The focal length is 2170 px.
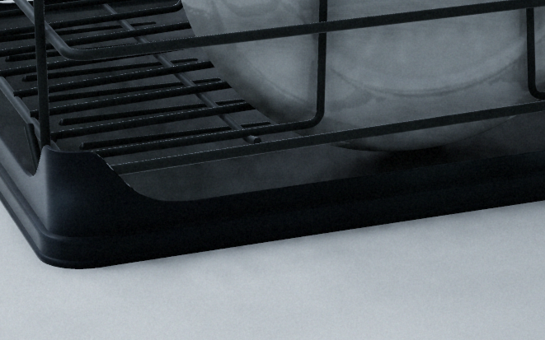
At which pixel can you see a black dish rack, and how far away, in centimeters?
[106,54], 72.7 centimeters

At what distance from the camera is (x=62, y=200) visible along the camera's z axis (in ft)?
2.422

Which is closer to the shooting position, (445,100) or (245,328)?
(245,328)

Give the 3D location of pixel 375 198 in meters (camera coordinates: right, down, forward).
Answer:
(0.037, 0.010, 0.770)

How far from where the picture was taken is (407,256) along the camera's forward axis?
0.743 m

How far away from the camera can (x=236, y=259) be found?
0.745 m

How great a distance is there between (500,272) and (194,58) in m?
0.250

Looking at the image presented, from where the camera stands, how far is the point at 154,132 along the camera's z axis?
0.844 metres

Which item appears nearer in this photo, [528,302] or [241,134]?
[528,302]

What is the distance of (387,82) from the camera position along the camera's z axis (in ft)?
2.561

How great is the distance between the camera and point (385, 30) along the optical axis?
0.775 meters

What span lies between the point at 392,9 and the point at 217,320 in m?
0.145

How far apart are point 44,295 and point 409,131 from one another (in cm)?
14.6

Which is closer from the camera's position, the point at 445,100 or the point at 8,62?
the point at 445,100

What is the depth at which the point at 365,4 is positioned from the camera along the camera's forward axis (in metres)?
0.769

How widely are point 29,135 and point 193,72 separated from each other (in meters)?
0.149

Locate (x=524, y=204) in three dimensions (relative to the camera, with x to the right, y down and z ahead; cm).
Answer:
(9.2, 1.3, 78.8)

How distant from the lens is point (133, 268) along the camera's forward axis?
0.739 meters
